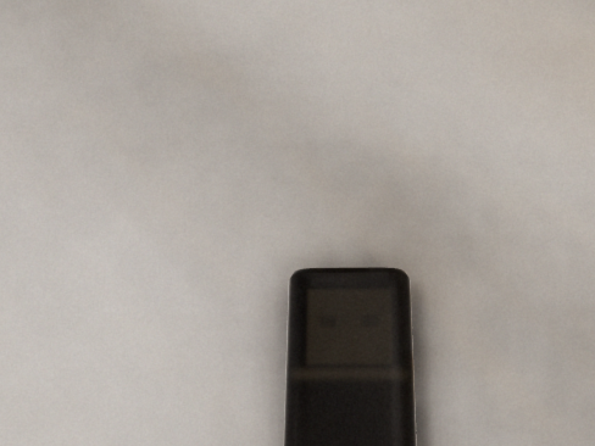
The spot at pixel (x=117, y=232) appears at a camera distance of 6 inches.
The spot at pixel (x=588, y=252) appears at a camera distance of 5 inches.
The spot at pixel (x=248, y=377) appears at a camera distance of 5 inches.
